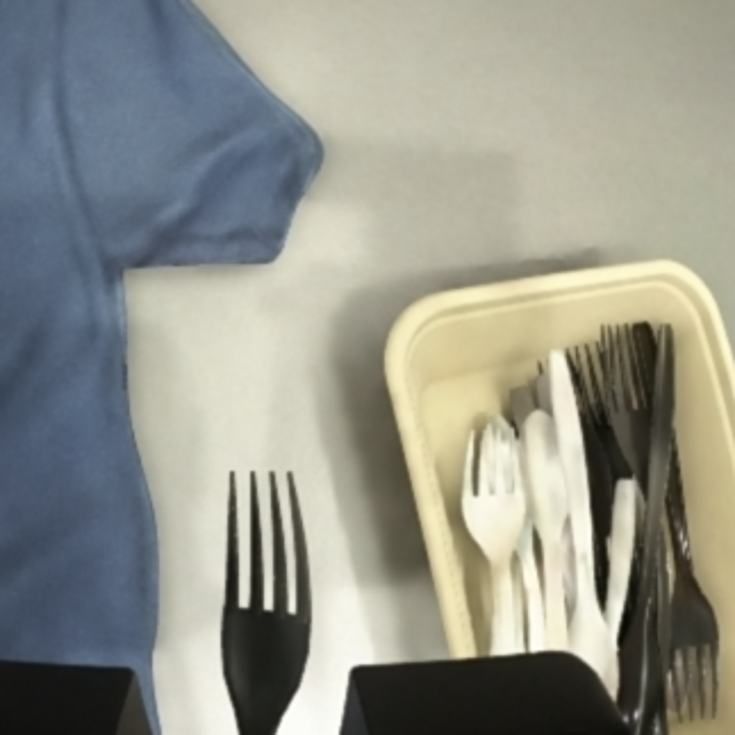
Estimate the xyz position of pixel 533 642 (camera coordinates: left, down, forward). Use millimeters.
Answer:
(-66, 103, 238)

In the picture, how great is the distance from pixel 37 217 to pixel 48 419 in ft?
0.269

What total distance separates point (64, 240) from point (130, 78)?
0.082 m

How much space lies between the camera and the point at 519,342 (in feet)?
0.851

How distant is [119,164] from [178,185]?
0.027 meters

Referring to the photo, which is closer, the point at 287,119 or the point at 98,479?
the point at 98,479

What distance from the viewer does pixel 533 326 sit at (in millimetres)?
252

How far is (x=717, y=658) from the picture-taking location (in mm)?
253

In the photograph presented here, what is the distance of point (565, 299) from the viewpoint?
0.798 feet

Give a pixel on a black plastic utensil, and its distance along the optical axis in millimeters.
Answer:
(647, 688), 232 millimeters

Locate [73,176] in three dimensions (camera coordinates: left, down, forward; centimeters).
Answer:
(11.3, -7.8, 24.0)

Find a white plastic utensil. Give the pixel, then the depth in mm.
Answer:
(601,651), 232 mm

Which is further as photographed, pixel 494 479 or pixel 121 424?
pixel 494 479

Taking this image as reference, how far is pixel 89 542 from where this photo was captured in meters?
0.213

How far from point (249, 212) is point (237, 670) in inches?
7.06

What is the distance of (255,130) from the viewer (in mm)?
264

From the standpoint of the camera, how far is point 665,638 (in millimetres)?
251

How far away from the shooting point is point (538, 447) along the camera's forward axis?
0.826 feet

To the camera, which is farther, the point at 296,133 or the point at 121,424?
the point at 296,133

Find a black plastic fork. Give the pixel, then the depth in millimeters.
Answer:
(278, 642), 138 millimeters
